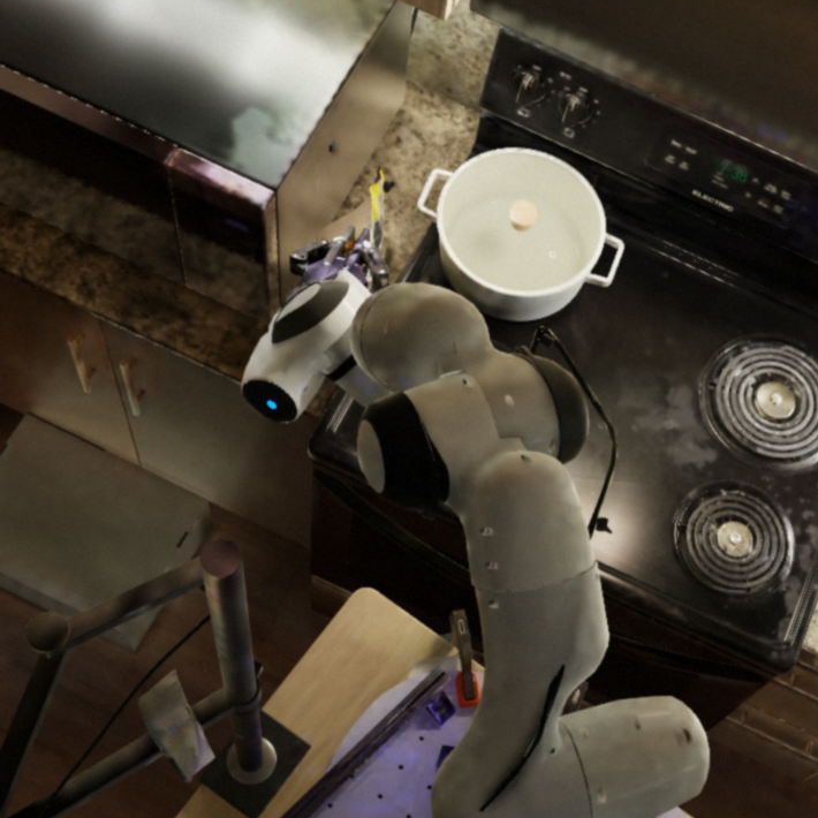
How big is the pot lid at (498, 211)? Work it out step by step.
Physical size ≈ 24.7 cm
Edge pixels: (444, 184), (595, 260)
Size in the image = √((595 - 444)² + (260 - 184)²) = 169 px
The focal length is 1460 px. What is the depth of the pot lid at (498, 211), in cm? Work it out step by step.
Distance = focal length × physical size / size in the image = 1460 × 24.7 / 169 = 213.4 cm
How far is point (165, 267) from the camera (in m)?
2.15
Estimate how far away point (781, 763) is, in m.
2.76
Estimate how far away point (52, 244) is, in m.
2.19
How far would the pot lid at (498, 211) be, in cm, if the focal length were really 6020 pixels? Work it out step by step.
Distance = focal length × physical size / size in the image = 6020 × 24.7 / 169 = 879.8 cm
